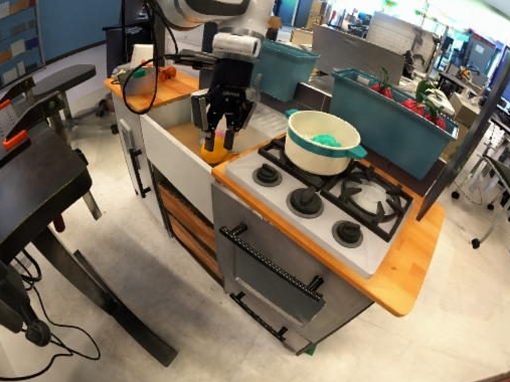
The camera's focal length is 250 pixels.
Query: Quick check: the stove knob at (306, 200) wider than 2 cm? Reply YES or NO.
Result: YES
